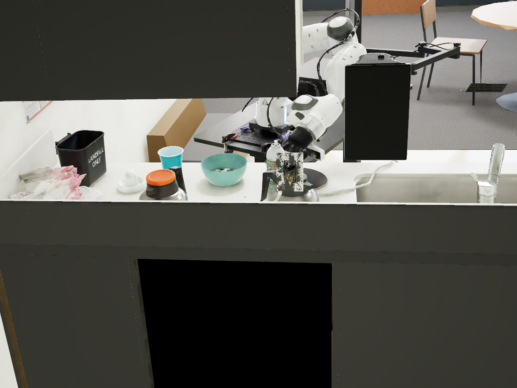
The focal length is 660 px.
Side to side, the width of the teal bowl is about 0.16 m.
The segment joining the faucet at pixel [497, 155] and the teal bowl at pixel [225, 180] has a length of 0.90 m.
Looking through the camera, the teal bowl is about 2.36 m away.
